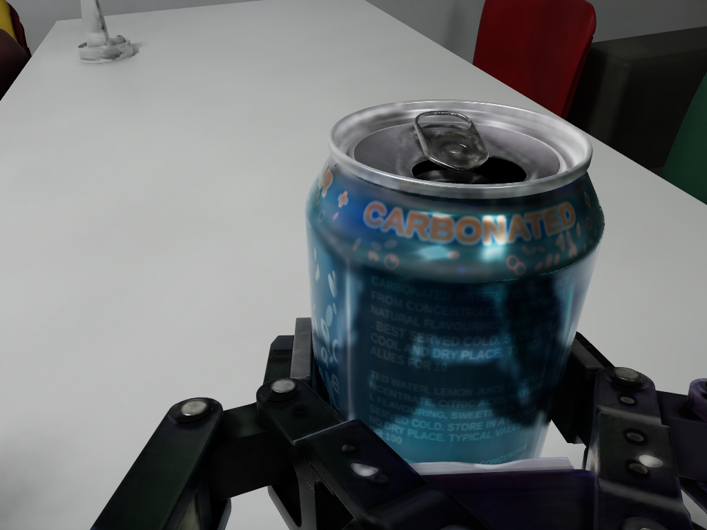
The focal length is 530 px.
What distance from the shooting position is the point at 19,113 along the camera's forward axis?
2.574 ft

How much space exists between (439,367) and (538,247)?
1.18 inches

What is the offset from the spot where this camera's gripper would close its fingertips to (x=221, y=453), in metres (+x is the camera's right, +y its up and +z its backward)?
(-0.048, -0.016, 0.061)

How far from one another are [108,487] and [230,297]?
6.52 inches

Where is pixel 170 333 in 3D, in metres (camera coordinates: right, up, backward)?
(-0.135, -0.051, -0.394)

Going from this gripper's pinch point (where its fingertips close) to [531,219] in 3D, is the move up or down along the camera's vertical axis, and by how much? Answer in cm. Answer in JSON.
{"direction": "up", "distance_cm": 3.1}

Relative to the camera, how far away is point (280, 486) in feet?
0.388

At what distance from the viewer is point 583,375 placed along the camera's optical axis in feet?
0.424

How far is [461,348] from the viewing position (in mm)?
101

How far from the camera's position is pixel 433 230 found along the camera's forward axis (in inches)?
3.68

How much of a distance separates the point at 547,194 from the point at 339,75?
2.713ft

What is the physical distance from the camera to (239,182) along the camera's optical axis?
0.581 m

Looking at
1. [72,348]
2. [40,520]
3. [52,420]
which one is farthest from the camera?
[72,348]

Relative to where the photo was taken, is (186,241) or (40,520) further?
(186,241)

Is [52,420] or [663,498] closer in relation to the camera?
[663,498]

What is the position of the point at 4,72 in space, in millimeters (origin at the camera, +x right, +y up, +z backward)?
(-638, 352, -972)

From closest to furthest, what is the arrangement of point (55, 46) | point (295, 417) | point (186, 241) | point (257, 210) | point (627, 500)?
point (627, 500), point (295, 417), point (186, 241), point (257, 210), point (55, 46)

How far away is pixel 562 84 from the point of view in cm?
114.2

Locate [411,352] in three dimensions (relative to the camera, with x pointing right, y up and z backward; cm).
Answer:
(1.1, -1.7, -10.4)

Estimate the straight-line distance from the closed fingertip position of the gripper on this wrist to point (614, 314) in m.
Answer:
0.279

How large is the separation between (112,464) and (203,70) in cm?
77.1

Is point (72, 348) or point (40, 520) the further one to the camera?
point (72, 348)

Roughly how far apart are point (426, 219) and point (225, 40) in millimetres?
1115

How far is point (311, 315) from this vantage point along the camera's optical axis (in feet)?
0.425

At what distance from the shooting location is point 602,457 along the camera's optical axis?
0.089m

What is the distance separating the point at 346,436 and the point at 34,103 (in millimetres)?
915

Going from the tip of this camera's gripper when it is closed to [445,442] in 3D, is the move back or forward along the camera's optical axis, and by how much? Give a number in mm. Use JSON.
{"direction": "back", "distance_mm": 55}
